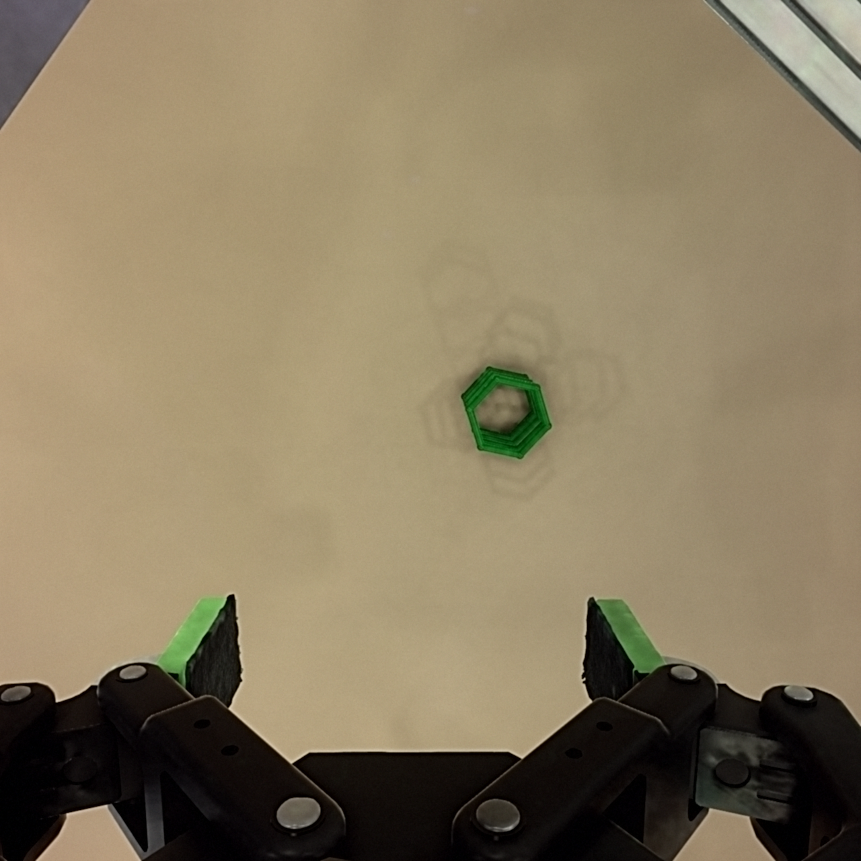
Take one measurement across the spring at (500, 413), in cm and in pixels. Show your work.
True span: about 3.2 cm
Opposite edges: (470, 423), (544, 400)
Span in the image = sqrt((544 - 470)^2 + (423 - 400)^2) = 77 px
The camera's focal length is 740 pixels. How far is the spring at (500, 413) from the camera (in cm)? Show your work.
Depth = focal length * true span / span in the image = 740 * 3.2 / 77 = 30.8 cm
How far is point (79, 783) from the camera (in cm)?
13.0
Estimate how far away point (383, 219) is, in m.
0.33
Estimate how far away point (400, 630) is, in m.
0.37
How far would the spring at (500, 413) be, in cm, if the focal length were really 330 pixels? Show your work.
Depth = focal length * true span / span in the image = 330 * 3.2 / 77 = 13.7 cm
